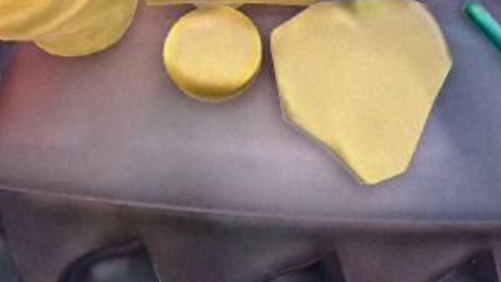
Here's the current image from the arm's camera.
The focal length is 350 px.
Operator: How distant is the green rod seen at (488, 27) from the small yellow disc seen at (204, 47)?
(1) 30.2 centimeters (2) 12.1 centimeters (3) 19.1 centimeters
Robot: 3
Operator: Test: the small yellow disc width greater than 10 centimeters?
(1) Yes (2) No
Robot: 2
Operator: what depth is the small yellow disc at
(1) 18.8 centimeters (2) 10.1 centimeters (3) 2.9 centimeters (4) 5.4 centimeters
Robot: 1
